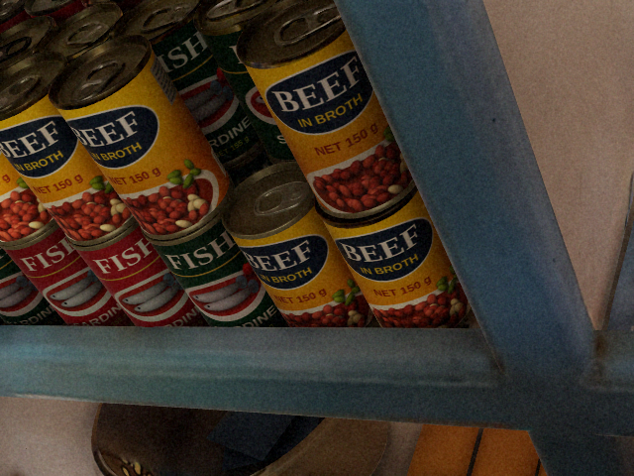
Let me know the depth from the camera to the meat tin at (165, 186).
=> 0.457 m
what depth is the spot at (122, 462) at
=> 0.893 m
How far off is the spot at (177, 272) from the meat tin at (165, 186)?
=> 0.057 m
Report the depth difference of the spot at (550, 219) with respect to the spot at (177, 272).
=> -0.128 m
